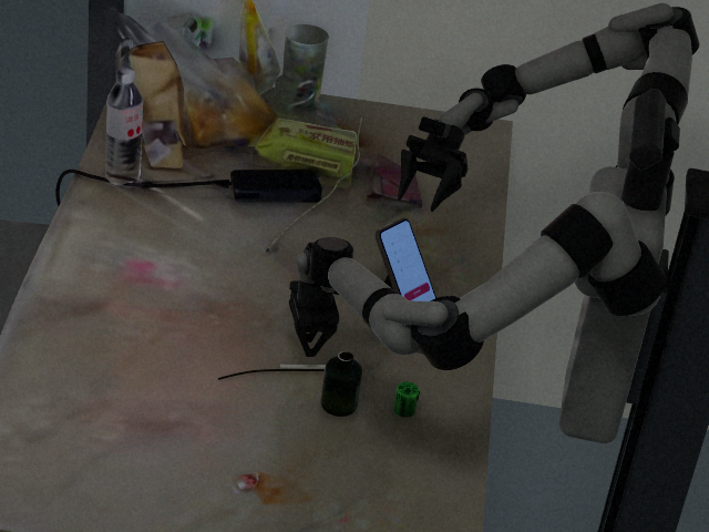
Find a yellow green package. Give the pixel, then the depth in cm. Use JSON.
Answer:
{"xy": [334, 147], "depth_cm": 324.0}

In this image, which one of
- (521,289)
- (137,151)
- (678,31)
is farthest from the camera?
(137,151)

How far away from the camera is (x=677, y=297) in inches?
100.53

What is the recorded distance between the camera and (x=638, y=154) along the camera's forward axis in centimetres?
237.8

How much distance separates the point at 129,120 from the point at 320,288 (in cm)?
63.3

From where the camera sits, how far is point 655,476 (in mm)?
2741

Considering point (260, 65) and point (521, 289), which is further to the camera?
point (260, 65)

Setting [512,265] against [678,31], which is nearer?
[512,265]

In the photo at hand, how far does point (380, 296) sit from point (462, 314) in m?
0.150

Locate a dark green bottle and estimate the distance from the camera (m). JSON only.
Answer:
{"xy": [334, 384], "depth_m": 2.680}

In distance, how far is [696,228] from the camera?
248.1cm

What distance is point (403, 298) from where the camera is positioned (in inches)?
95.49

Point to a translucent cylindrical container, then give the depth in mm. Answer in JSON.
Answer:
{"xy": [305, 88], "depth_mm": 3465}

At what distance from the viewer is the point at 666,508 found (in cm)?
277.4

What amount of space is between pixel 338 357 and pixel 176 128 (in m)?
0.732

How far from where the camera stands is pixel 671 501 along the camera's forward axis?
2764mm

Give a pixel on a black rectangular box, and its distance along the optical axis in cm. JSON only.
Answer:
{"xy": [289, 192], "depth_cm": 318.6}

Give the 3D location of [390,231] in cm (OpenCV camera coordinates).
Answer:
(6.1, -5.9, 289.1)

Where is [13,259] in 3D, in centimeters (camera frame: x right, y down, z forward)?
(-69.1, -1.2, 345.0)

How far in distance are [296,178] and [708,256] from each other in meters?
0.973

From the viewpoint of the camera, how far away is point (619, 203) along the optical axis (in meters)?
2.353
